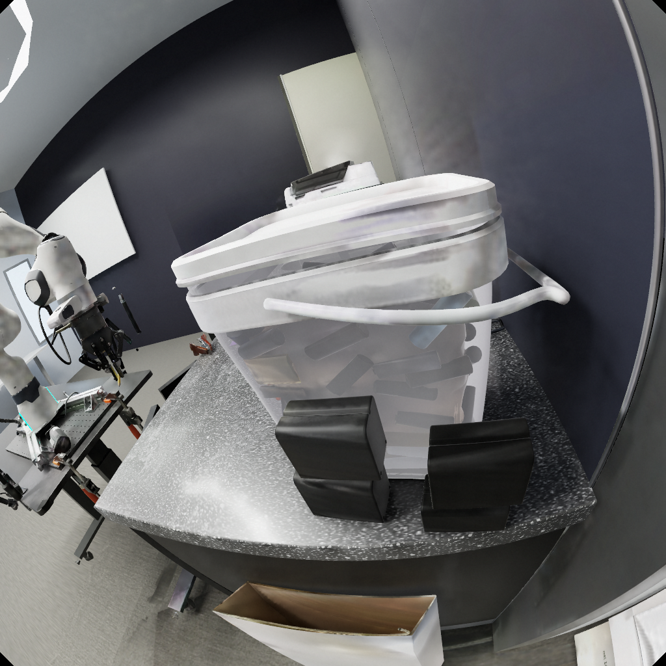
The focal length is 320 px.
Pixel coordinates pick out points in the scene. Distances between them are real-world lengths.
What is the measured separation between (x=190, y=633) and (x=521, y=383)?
1369 millimetres

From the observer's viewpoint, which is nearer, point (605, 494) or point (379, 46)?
point (605, 494)

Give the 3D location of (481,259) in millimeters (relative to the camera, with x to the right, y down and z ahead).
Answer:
(72, -36, 140)

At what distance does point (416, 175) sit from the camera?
1.058 metres

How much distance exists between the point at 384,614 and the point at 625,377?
1.607ft

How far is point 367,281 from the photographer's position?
0.509 feet

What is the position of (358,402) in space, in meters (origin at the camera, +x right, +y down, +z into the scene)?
(0.018, 0.050, 0.223)

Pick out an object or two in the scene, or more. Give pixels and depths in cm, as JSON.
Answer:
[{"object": "black block", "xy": [456, 466], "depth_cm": 17.5}, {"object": "open carton", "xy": [405, 635], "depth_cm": 27.0}]

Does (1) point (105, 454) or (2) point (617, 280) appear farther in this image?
(1) point (105, 454)

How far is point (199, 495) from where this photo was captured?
0.325 meters

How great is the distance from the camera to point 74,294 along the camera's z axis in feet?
1.638

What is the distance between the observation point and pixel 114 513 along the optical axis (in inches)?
12.42

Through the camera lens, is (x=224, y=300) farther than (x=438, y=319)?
Yes

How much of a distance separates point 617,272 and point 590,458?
6.46 inches

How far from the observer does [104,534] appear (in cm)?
119.6

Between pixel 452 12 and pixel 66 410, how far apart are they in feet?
4.350

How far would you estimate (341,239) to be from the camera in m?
0.150

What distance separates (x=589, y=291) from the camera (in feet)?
0.600
